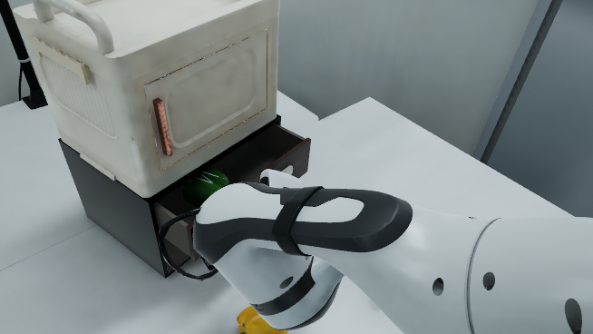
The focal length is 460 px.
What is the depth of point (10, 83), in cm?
129.7
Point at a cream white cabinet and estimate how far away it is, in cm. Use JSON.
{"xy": [101, 48], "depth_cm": 58.7}
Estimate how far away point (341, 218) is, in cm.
36.2
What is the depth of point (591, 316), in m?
0.248
